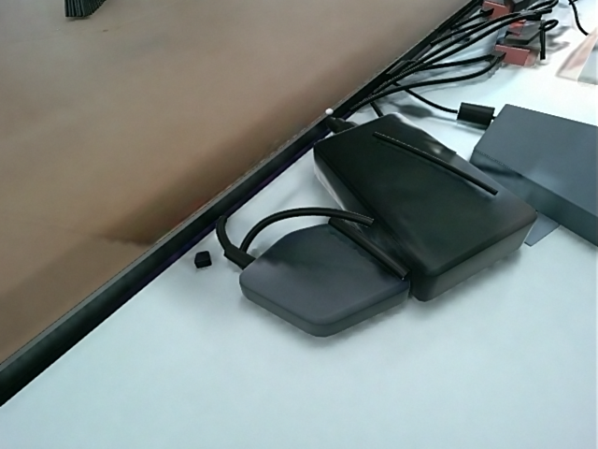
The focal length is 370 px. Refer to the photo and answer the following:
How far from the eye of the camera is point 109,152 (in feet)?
1.195

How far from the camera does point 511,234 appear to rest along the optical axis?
9.32 inches

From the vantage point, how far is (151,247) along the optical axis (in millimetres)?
277

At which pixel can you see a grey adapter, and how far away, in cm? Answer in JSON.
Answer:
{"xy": [333, 295], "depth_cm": 22.8}

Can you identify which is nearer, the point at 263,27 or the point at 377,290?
the point at 377,290

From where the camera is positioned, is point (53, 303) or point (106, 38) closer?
point (53, 303)

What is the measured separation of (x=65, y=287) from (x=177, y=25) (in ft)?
1.605

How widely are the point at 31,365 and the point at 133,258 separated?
8.7 centimetres

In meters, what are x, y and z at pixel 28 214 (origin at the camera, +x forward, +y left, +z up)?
(0.310, 0.224, 0.008)

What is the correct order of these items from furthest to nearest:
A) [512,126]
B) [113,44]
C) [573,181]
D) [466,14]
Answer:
[466,14]
[113,44]
[512,126]
[573,181]

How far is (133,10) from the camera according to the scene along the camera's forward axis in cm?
65.4

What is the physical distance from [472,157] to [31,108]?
48.1 centimetres

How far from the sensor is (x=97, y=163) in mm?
353

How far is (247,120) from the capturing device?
0.388m

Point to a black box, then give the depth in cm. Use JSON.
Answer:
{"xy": [448, 244], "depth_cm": 23.2}

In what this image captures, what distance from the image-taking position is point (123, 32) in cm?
58.5

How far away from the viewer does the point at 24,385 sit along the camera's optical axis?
0.750 ft

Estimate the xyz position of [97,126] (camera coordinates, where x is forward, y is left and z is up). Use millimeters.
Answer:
(398, 214, 104)

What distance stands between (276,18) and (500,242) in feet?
1.672
